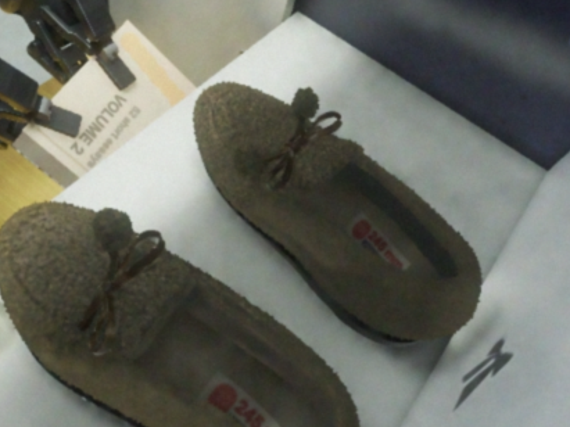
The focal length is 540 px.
the surface at [272, 354] ↔ the surface at [511, 22] distance: 32.8 centimeters
the brown fuzzy shoe at pixel [205, 377] distance from lens: 31.6 centimeters
front-most of the surface at [366, 226], the surface at [272, 354]: The surface at [272, 354]
the surface at [541, 257] camera depth: 34.8 centimeters
estimated depth of the surface at [511, 22]: 44.9 centimeters
distance from camera to the surface at [316, 36]: 54.8 centimeters
the surface at [28, 115] depth estimate: 44.6 centimeters
the surface at [250, 178] camera distance: 36.3 centimeters
